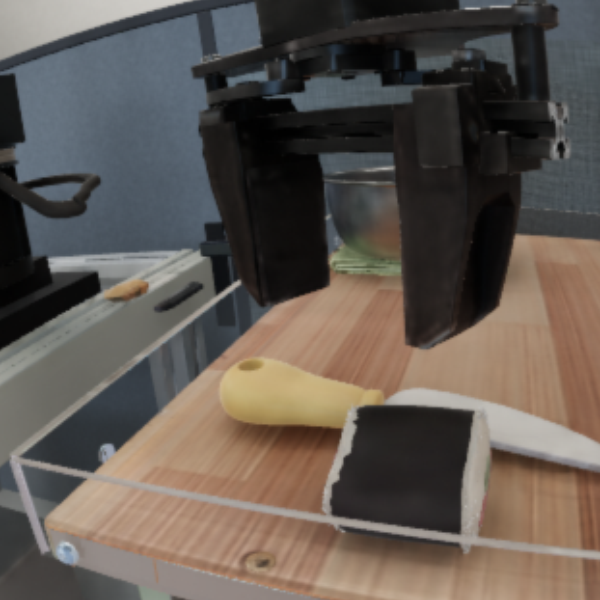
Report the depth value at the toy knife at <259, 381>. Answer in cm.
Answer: 17.9 centimetres
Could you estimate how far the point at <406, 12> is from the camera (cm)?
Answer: 11.8 centimetres
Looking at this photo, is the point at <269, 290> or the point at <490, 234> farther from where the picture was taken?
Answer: the point at <269, 290>
